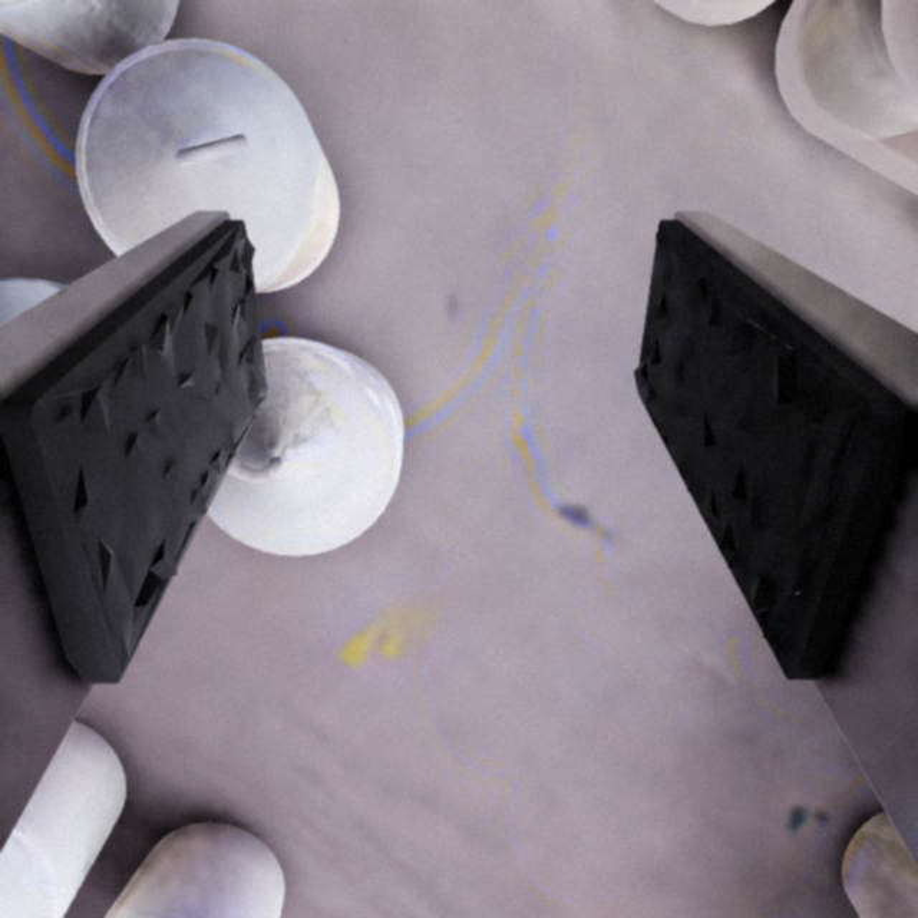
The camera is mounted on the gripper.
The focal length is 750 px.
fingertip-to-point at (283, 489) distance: 5 cm
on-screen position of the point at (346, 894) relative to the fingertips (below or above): Below
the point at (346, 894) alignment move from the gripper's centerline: Left: 3 cm, down: 15 cm
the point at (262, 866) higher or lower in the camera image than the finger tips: Lower
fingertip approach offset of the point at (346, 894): 2 cm
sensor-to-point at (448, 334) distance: 16 cm
